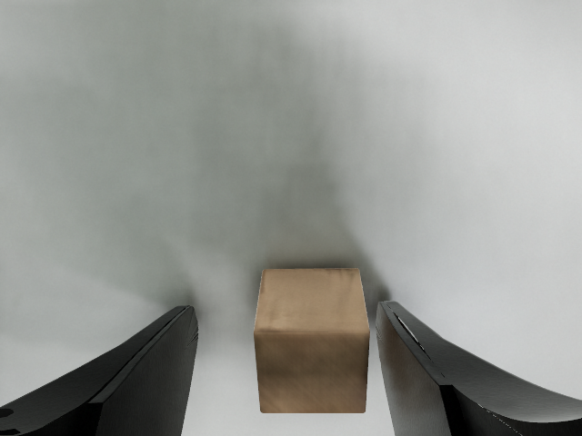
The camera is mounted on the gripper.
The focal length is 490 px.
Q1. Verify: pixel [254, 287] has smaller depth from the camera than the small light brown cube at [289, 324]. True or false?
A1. false

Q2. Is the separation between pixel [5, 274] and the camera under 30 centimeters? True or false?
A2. true

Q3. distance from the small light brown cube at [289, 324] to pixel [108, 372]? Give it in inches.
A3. 1.8 inches

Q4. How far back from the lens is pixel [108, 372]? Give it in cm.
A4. 9.7 centimeters

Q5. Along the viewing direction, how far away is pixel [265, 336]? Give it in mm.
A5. 122 millimeters

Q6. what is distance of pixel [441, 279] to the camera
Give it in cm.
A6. 14.8 centimeters

